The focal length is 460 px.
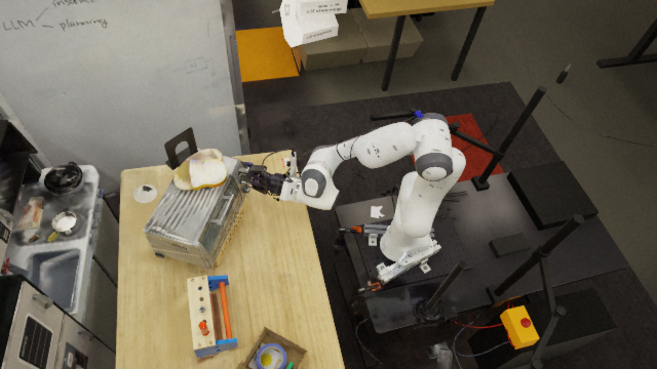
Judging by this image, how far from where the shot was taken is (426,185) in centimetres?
146.9

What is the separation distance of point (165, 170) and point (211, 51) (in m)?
0.612

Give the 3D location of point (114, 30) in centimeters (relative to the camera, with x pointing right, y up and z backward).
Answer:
(-88.1, 63.6, -189.0)

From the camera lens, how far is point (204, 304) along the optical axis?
5.118 feet

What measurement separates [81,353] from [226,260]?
59.0 centimetres

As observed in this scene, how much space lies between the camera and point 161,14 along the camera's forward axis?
75.56 inches

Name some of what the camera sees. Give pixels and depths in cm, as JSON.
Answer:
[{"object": "silver toaster oven", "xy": [201, 211], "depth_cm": 161.8}, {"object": "blue masking tape", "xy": [283, 353], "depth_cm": 157.1}, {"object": "black stand", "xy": [185, 136], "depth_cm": 163.5}, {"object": "toy bread slice", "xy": [210, 172], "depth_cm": 166.0}]

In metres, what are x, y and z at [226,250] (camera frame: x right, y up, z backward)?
(-0.403, -0.261, -1.811)

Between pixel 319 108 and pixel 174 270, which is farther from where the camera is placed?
pixel 319 108

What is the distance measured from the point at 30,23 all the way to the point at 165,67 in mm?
547

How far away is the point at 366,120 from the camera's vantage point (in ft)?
11.129

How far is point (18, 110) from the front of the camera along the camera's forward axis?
2.005 metres

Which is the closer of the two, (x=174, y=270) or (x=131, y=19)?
(x=174, y=270)

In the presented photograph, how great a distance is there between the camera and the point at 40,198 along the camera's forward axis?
5.942ft

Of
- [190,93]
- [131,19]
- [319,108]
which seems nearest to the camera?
[131,19]

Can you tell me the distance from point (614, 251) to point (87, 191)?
2.293 metres

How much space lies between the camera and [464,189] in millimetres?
2194

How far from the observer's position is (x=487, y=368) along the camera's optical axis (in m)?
2.350
